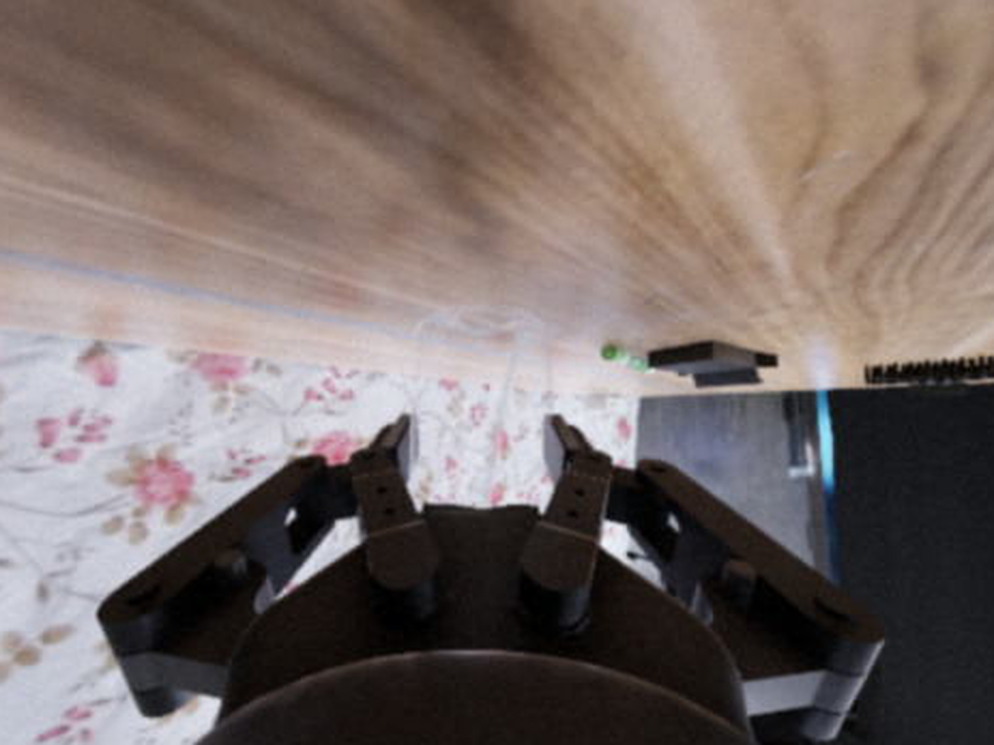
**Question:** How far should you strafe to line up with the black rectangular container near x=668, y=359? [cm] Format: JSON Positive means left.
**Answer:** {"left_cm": -20.4}

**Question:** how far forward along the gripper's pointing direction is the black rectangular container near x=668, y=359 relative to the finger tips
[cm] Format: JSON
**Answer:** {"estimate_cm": 21.8}

